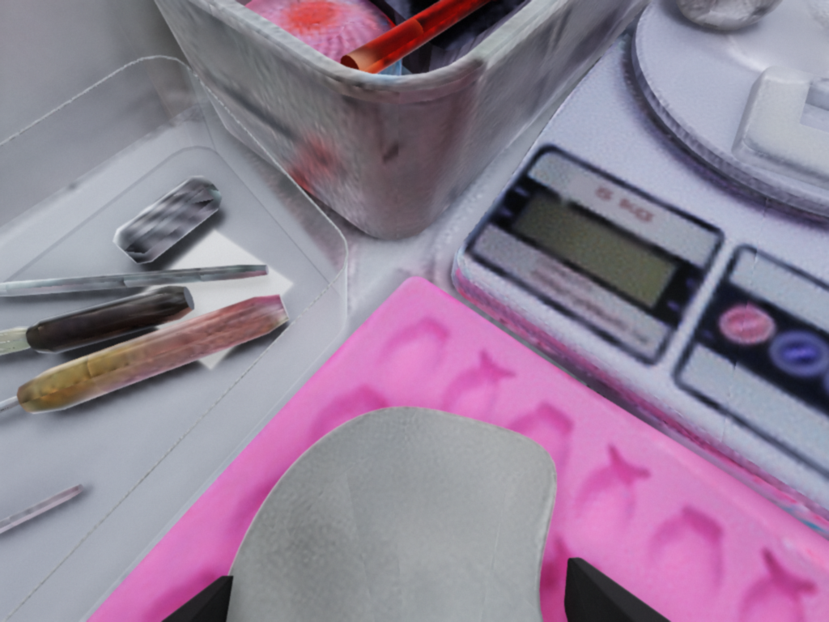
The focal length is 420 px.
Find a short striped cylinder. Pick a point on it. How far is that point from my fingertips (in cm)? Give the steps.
Where the fingertips would meet: at (402, 590), depth ≈ 9.7 cm
Short striped cylinder: at (171, 208), depth ≈ 13.6 cm
Ahead = object depth - fingertip depth = 13.6 - 9.7 = 3.9 cm
Right of the fingertips ≈ -7.6 cm
Down from the fingertips ≈ -9.7 cm
Distance = √(ahead² + right² + down²) = √(3.9² + (-7.6)² + (-9.7)²) = 12.9 cm
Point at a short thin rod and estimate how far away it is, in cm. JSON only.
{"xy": [3, 524], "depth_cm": 10.4}
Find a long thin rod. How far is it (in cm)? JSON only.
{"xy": [73, 283], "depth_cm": 13.2}
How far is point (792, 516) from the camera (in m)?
0.110
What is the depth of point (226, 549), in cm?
10.5
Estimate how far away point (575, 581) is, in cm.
9.2
